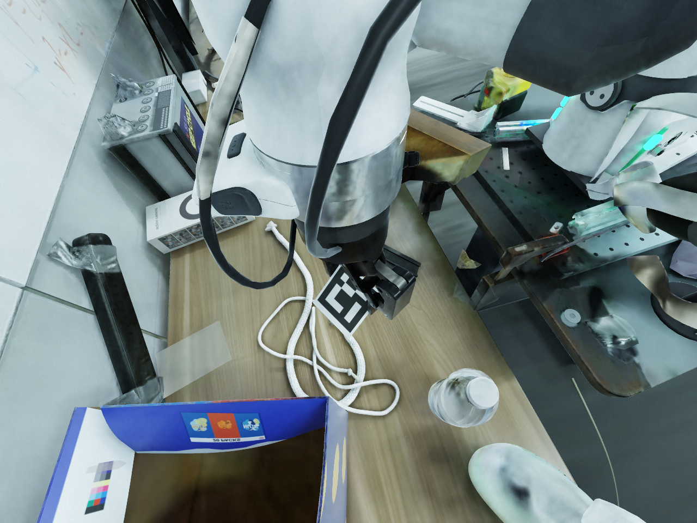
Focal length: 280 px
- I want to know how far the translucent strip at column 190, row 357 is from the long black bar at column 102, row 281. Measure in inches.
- My estimate is 7.8 inches.
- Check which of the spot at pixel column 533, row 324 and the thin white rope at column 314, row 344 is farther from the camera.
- The spot at pixel column 533, row 324 sits farther back.
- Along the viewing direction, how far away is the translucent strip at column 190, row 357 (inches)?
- 21.2 inches from the camera.
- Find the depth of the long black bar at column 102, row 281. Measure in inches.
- Around 18.0 inches.
